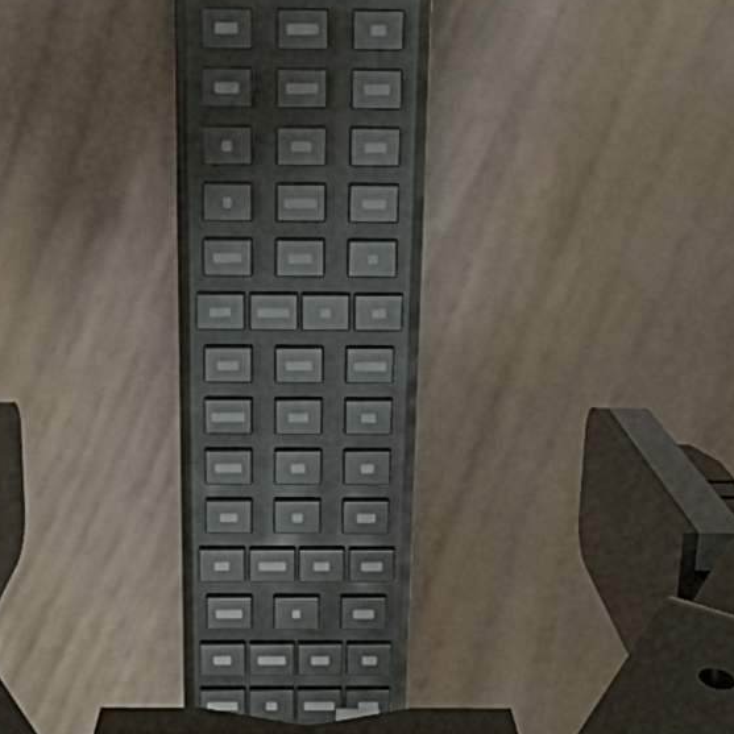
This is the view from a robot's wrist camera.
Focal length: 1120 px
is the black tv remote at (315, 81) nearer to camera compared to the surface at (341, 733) No
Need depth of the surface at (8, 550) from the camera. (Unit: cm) About 14.3 cm
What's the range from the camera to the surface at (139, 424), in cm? About 21.3 cm
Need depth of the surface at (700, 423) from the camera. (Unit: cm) About 21.9 cm
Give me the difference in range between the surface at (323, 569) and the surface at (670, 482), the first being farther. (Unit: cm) About 7.7 cm
